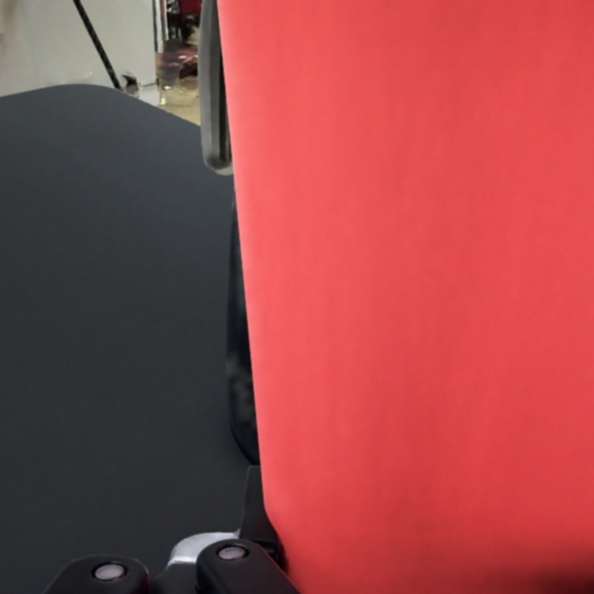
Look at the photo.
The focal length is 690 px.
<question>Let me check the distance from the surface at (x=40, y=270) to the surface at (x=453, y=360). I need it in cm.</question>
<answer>36.9</answer>
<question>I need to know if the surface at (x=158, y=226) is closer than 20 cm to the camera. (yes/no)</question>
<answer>No.</answer>
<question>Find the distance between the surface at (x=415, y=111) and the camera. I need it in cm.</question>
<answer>7.2</answer>
